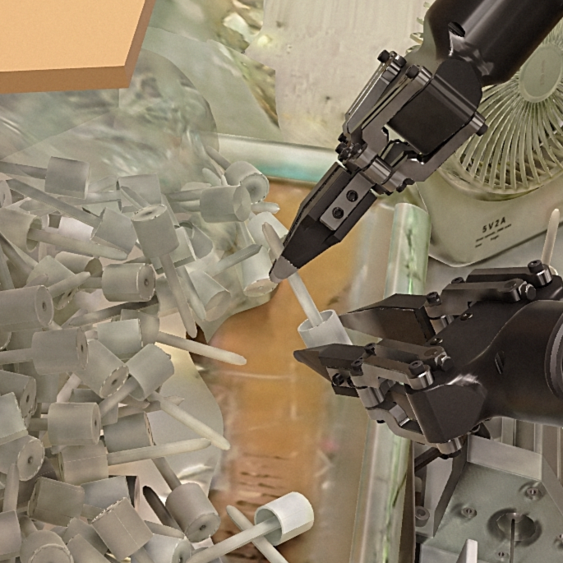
Where along the depth axis is point (183, 287), counting from the camera? Round it.
86 cm
Give me the range from the camera to point (470, 504). Round it.
87 cm
Compute the depth of point (306, 77) in camera coordinates. Round it.
129 cm
Looking at this photo, is point (55, 337) farther from the camera than point (246, 362)? Write 1 for yes and 0 for no.
0
hey which is further back, point (117, 320) or point (10, 32)
point (117, 320)
Please compute the straight-line distance between point (246, 362) and point (117, 320). Round it.
7 cm
